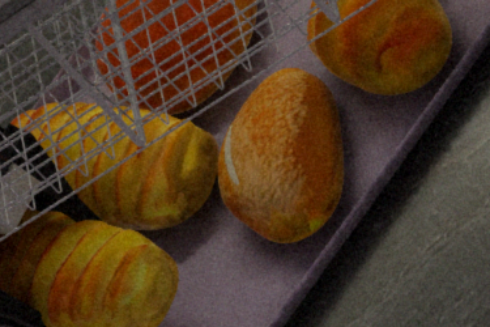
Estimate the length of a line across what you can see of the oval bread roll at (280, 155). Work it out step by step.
Physical span ≈ 6.9 cm
Edge pixels: (219, 155), (343, 155)
Apparent span = 343 − 219 = 124 px
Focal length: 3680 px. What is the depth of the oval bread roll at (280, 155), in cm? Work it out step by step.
Distance = focal length × physical span ÷ apparent span = 3680 × 6.9 ÷ 124 = 204.8 cm
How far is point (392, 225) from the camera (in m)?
1.907
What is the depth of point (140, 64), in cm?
202.3
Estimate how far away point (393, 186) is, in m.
1.921
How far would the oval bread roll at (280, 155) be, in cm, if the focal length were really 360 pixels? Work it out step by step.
Distance = focal length × physical span ÷ apparent span = 360 × 6.9 ÷ 124 = 20.0 cm
